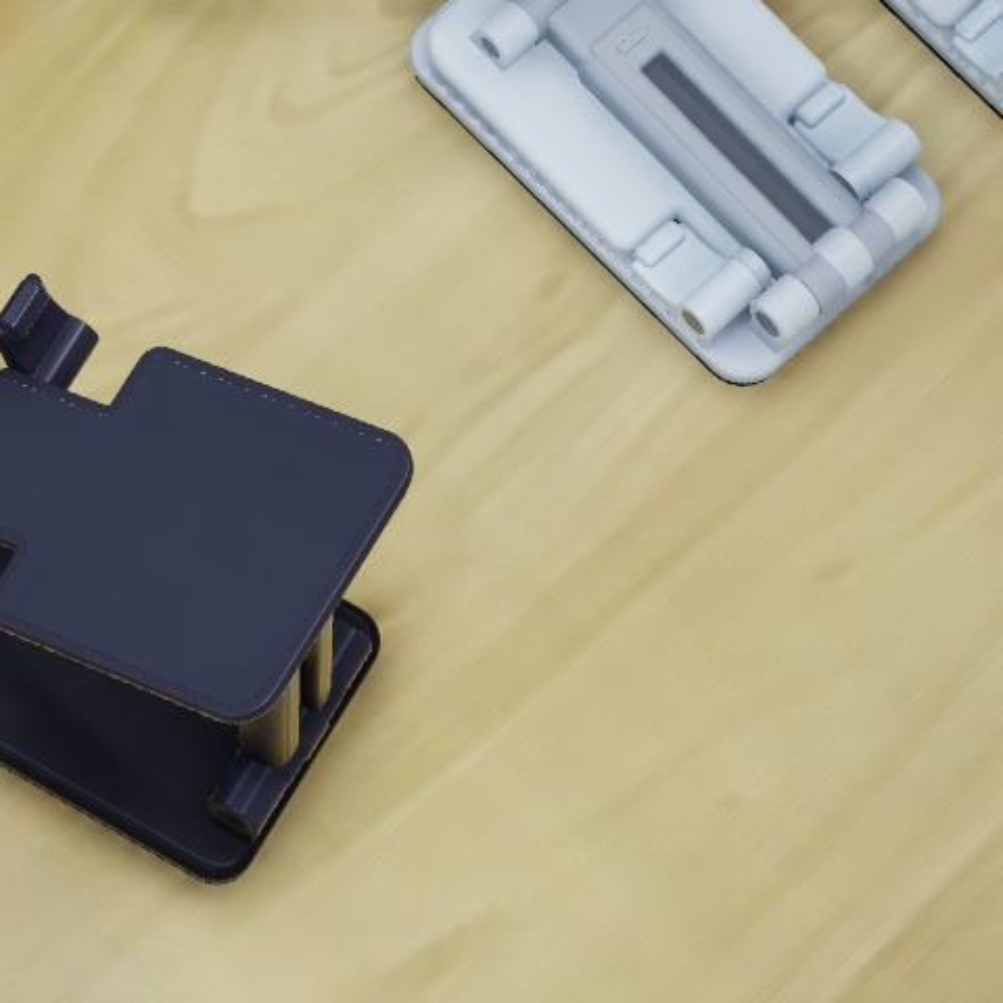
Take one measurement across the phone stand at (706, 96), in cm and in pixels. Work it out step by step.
True size: about 6.7 cm
Edge pixels: (571, 233), (781, 21)
Apparent size = sqrt((781 - 571)^2 + (233 - 21)^2) = 298 px
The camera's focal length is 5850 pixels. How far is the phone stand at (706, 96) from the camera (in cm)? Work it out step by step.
Distance from the camera = focal length * true size / apparent size = 5850 * 6.7 / 298 = 131.5 cm
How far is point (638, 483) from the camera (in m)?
1.27
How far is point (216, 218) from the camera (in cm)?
128.5
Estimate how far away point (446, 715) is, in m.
1.25
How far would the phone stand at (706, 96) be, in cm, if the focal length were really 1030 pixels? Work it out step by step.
Distance from the camera = focal length * true size / apparent size = 1030 * 6.7 / 298 = 23.2 cm
